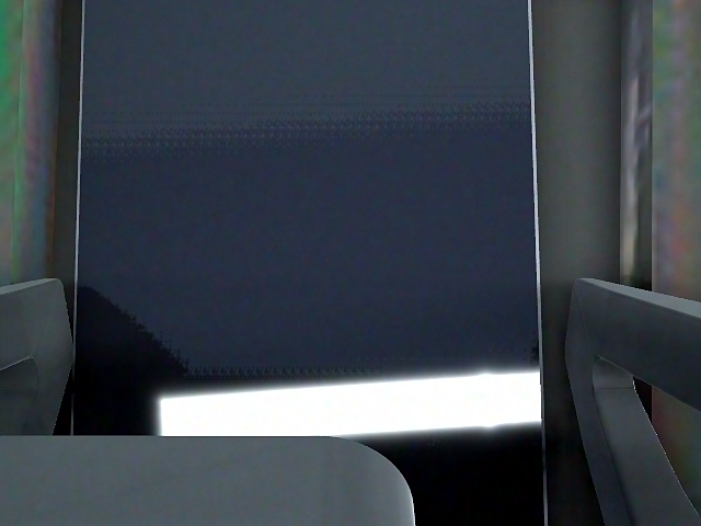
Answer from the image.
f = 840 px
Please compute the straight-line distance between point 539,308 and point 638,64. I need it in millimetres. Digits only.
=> 42
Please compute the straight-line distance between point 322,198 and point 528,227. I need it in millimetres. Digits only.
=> 33
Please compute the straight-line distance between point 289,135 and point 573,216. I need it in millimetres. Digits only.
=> 49
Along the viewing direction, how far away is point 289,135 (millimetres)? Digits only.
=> 137
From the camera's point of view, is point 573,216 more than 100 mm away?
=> Yes.
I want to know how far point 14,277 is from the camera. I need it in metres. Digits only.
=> 0.13
